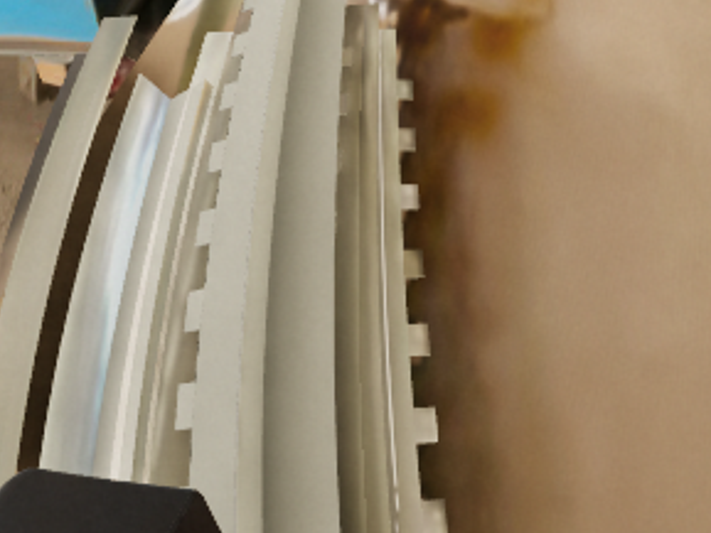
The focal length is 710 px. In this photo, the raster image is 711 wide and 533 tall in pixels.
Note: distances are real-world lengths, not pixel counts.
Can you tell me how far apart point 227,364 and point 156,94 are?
0.18 meters

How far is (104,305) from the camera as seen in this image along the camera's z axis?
0.893ft

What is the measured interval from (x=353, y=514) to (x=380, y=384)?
4.4 cm

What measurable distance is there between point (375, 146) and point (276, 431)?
0.411ft

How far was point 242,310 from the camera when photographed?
8.33 inches

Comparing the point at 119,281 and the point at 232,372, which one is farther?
the point at 119,281

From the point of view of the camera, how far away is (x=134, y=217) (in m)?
0.30

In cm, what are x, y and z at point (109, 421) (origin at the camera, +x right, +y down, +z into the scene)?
(-9.2, 5.6, 24.8)

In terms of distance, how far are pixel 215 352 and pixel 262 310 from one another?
30 millimetres

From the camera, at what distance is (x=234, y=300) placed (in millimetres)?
214

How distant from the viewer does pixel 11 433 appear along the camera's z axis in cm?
22.8

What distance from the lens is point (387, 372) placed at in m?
0.23

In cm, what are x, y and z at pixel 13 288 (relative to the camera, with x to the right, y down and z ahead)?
(-13.6, 1.0, 26.0)

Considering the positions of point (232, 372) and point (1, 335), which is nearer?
point (232, 372)

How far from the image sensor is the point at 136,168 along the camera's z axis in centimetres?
31.0

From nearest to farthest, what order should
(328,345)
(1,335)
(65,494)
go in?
(65,494) < (328,345) < (1,335)

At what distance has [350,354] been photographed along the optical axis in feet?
0.77
